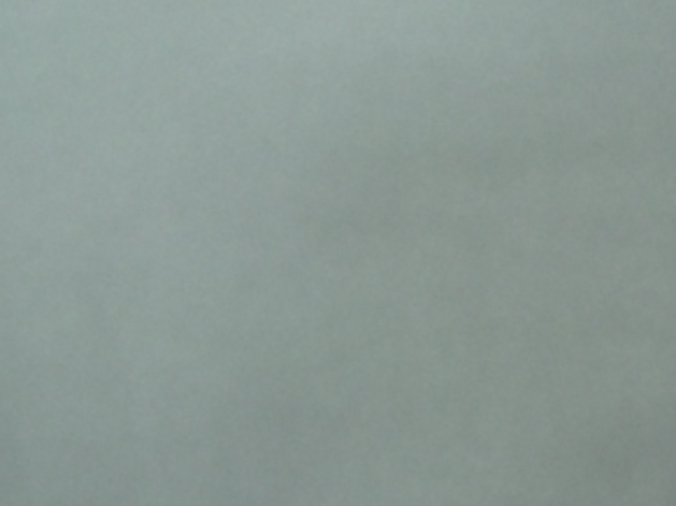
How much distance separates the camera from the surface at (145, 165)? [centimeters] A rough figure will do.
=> I'd estimate 16 cm.
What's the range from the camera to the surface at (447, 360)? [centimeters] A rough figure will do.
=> Close to 17 cm.
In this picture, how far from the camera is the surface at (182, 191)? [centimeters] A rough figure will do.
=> About 16 cm.
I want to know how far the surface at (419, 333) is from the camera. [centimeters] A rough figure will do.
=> 17 cm from the camera.
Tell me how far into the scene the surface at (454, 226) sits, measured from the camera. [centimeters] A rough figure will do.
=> Close to 16 cm.
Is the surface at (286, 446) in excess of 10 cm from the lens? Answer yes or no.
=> Yes.
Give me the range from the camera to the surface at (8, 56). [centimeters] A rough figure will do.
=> The surface at (8, 56) sits about 16 cm away.
